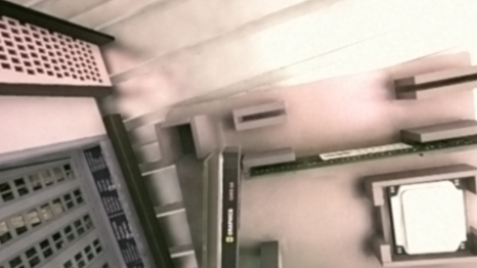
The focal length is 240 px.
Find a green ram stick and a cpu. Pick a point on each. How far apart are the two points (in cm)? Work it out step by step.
Green ram stick: at (342, 155), depth ≈ 15.4 cm
Cpu: at (419, 206), depth ≈ 15.9 cm
Difference in the image plane ≈ 6.3 cm
Depth difference = 15.9 - 15.4 = 0.5 cm
Straight-line distance = sqrt(difference in the image plane^2 + depth difference^2) = sqrt(6.3^2 + 0.5^2) = 6.3 cm
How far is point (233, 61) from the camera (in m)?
0.182
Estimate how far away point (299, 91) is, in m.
0.174
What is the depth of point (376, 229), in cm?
17.8
